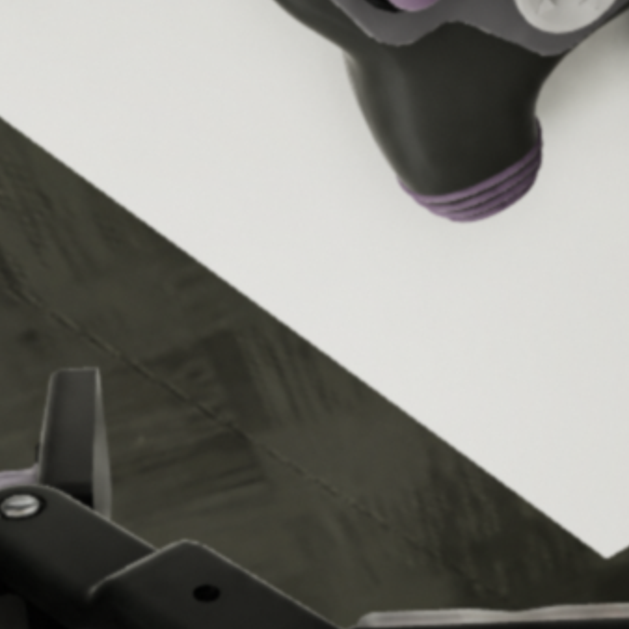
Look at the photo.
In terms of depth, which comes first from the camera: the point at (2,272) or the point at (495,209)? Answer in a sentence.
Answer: The point at (495,209) is nearer the lens.
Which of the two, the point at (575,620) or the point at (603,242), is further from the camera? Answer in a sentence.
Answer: The farther one is the point at (603,242).
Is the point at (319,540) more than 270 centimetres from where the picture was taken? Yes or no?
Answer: no
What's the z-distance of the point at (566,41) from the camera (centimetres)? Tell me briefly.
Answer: Looks like 21.5 centimetres.
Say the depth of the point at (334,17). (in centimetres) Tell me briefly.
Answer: 21.0 centimetres, roughly.
